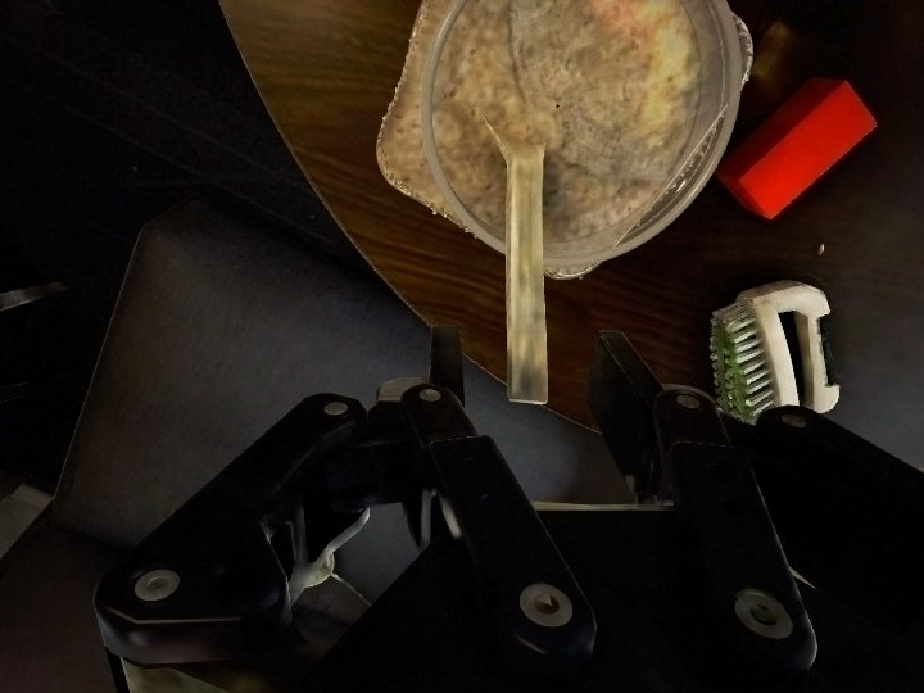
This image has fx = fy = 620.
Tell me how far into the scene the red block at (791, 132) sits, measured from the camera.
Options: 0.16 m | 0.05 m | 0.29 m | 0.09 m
0.29 m
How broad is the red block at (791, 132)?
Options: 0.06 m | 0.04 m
0.04 m
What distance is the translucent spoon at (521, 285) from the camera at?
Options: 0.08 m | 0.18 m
0.18 m
